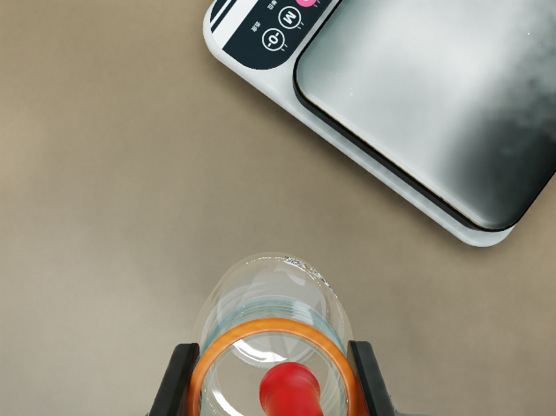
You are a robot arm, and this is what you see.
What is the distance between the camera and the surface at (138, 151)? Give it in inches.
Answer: The depth is 10.5 in.
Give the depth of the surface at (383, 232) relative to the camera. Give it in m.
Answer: It's 0.268 m away.
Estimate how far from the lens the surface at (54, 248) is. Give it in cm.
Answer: About 26.8 cm from the camera.
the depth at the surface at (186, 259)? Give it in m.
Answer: It's 0.268 m away.
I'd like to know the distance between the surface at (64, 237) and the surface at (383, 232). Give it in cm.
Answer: 18.2 cm or so.
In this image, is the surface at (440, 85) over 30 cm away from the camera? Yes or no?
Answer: No.
